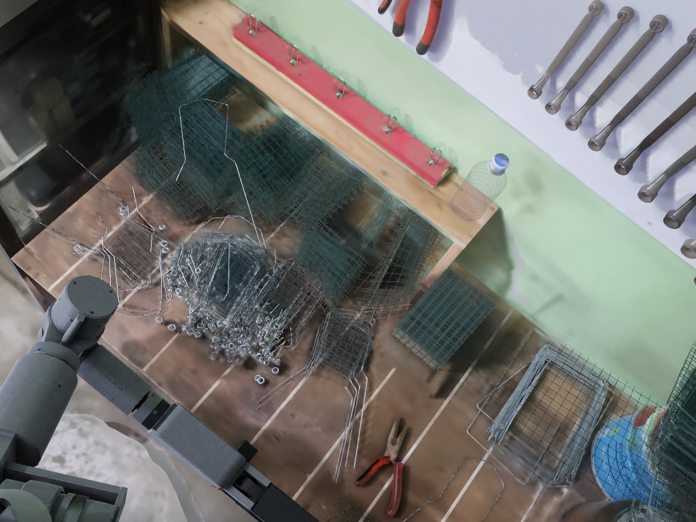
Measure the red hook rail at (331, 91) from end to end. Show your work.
True size ≈ 36.8 cm
Edges: (237, 22), (445, 175)
Size in pixels = √((445 - 237)² + (175 - 22)²) = 258 px
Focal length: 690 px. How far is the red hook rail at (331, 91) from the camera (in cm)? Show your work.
Depth = focal length · true size / size in pixels = 690 · 36.8 / 258 = 98.4 cm
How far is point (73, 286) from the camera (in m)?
0.840
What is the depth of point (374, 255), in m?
1.117
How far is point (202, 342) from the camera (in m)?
1.021
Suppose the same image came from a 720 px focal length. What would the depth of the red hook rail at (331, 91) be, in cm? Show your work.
Depth = focal length · true size / size in pixels = 720 · 36.8 / 258 = 102.7 cm
